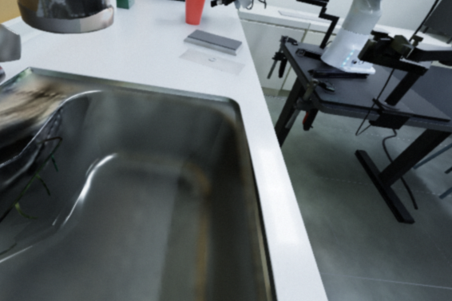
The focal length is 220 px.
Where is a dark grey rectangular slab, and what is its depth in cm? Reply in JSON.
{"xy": [229, 45], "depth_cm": 67.5}
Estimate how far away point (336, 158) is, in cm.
167.4
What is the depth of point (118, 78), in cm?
48.3
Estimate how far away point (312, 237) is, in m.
1.169
